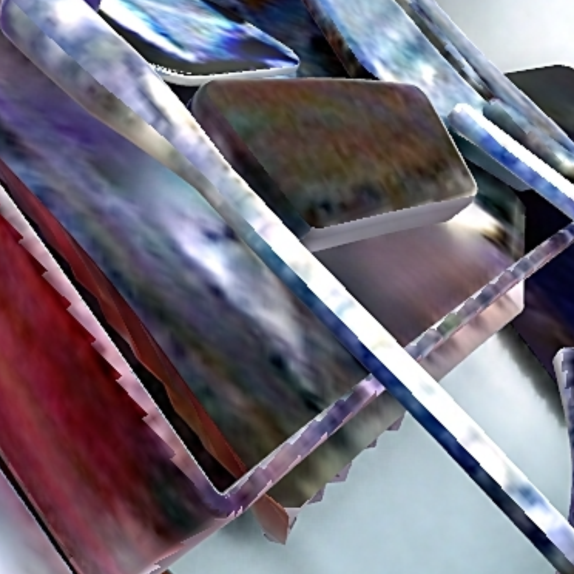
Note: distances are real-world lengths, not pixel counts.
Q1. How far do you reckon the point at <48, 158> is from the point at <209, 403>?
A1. approximately 43mm

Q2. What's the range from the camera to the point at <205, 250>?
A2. approximately 144mm

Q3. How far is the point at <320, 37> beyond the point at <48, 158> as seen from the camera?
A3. approximately 45mm

